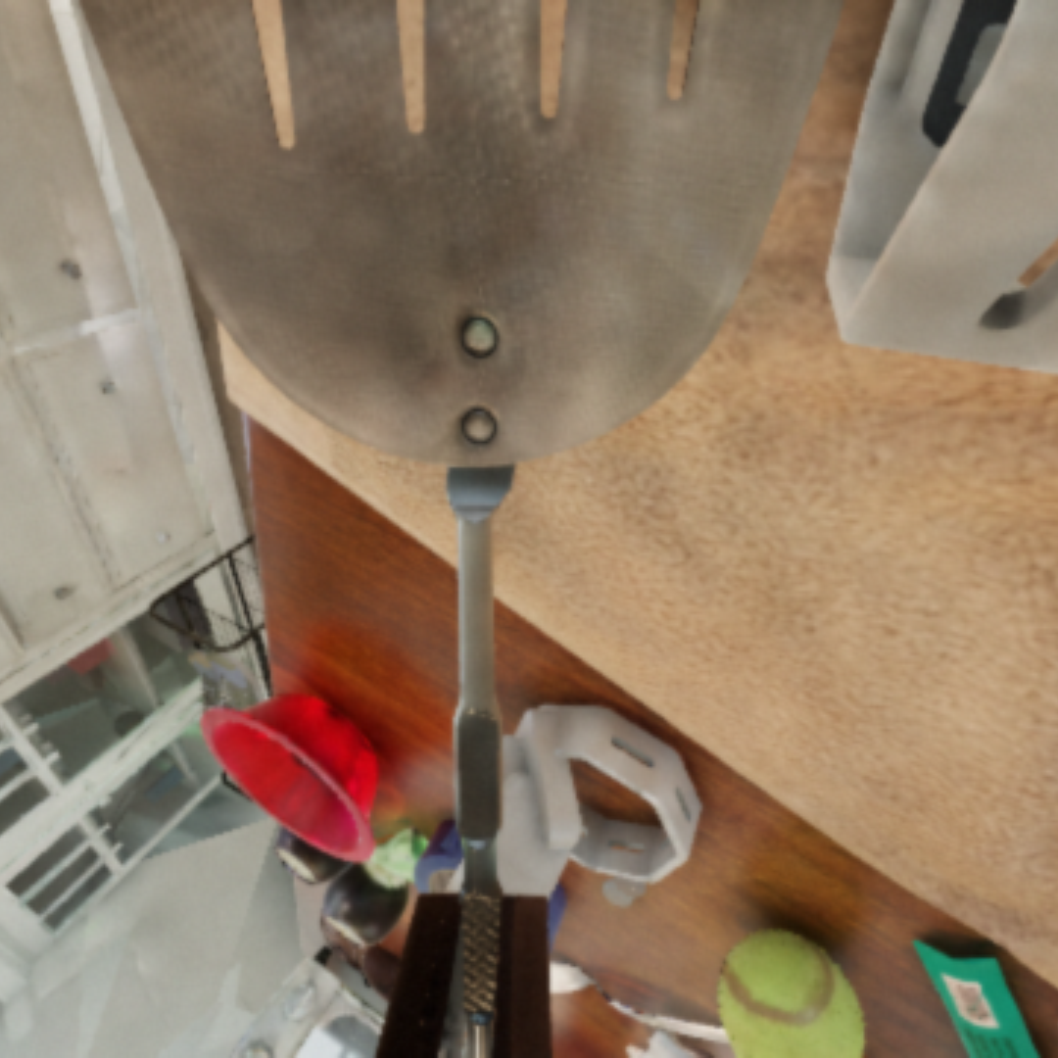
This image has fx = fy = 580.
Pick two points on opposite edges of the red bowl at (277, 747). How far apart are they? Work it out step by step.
Physical size: about 11.3 cm
Edges: (248, 708), (372, 832)
Size in pixels = sqrt((372 - 248)^2 + (832 - 708)^2) = 175 px
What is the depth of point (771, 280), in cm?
14.0
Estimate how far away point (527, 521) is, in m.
0.23
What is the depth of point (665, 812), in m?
0.25
